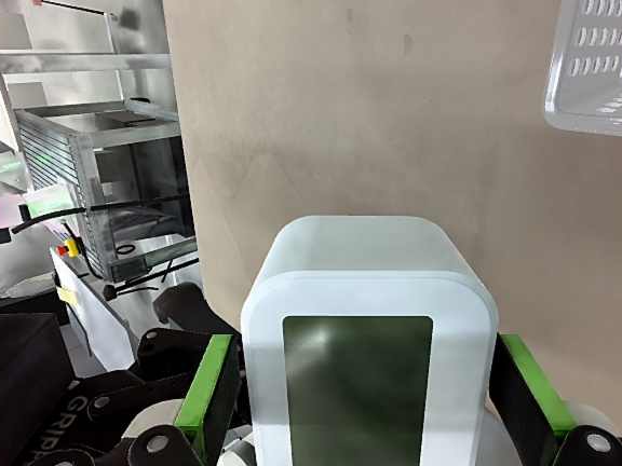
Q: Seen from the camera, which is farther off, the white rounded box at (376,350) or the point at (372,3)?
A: the point at (372,3)
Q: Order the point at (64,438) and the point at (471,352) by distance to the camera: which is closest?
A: the point at (471,352)
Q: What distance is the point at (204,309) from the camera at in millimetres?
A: 1873 mm
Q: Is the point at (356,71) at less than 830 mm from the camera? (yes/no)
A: yes
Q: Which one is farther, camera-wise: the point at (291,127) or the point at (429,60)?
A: the point at (291,127)
